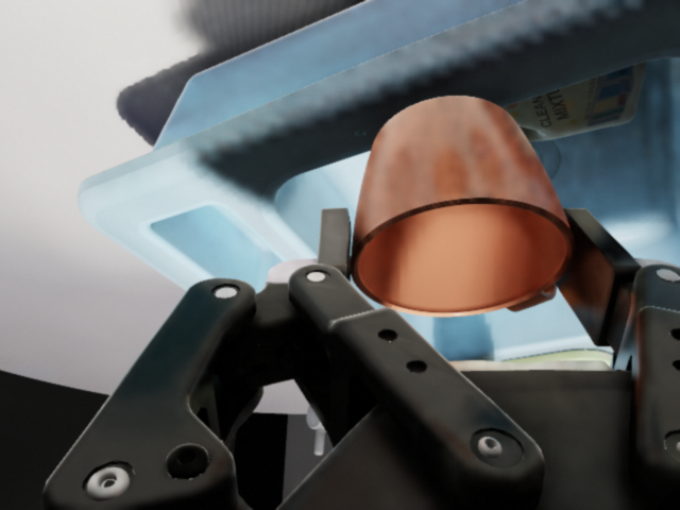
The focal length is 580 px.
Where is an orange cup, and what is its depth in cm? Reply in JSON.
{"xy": [457, 252], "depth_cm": 18.7}
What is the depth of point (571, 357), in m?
0.35
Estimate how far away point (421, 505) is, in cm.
7.4
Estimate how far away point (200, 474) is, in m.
0.08
